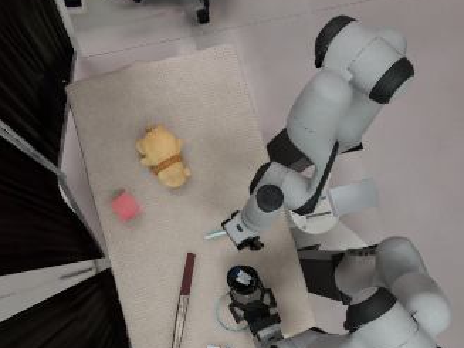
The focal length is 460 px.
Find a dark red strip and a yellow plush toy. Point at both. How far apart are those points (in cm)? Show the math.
Dark red strip: at (186, 283), depth ~ 148.6 cm
Yellow plush toy: at (165, 142), depth ~ 145.2 cm
Offset across the image ~ 45.6 cm
Depth offset = 148.6 - 145.2 = 3.4 cm
Total distance = sqrt(offset across the image**2 + depth offset**2) = sqrt(45.6**2 + 3.4**2) = 45.7 cm
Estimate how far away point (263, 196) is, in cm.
112.2
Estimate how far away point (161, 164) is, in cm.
145.3
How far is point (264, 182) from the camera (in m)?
1.150
